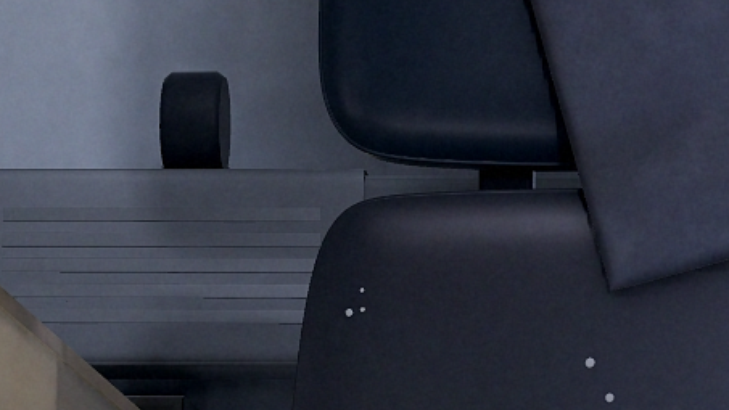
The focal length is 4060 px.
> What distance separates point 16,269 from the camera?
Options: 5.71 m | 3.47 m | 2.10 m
2.10 m
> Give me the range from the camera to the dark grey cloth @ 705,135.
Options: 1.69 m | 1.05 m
1.69 m
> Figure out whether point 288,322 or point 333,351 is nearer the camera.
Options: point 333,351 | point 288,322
point 333,351
